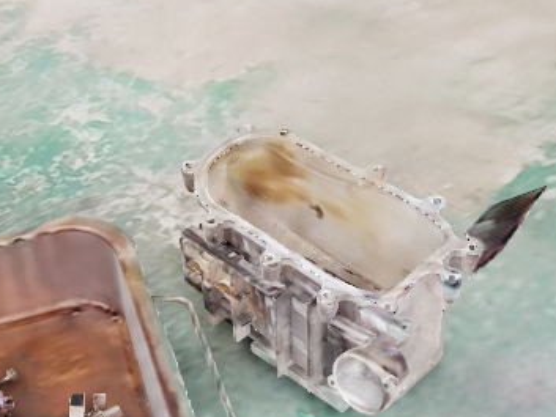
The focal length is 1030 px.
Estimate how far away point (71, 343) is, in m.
1.04
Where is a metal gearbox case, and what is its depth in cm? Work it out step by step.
Position in the image: (298, 288)
Opposite edges: (316, 394), (366, 168)
Apparent size = sqrt((366 - 316)**2 + (394 - 168)**2) = 231 px
True size ~ 21.6 cm
Distance = focal length * true size / apparent size = 1030 * 21.6 / 231 = 96.3 cm
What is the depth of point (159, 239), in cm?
114.4
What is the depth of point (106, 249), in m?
1.01
